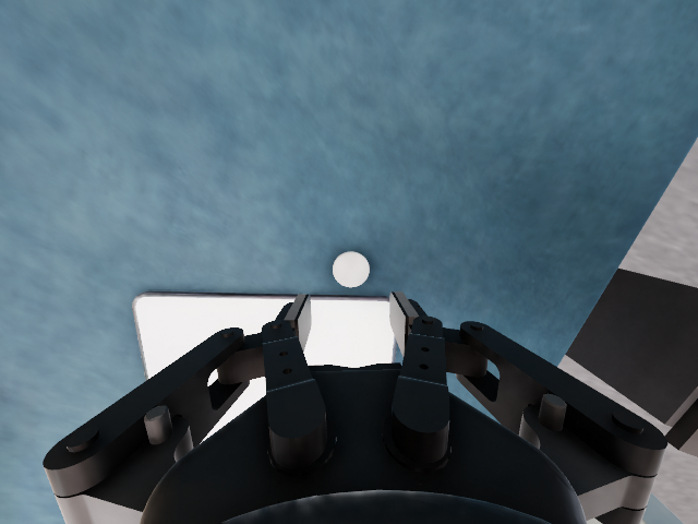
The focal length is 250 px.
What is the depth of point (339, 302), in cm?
20.6
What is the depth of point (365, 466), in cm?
5.0
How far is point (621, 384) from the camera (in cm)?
29.5
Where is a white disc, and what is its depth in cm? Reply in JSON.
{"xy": [354, 273], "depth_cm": 19.3}
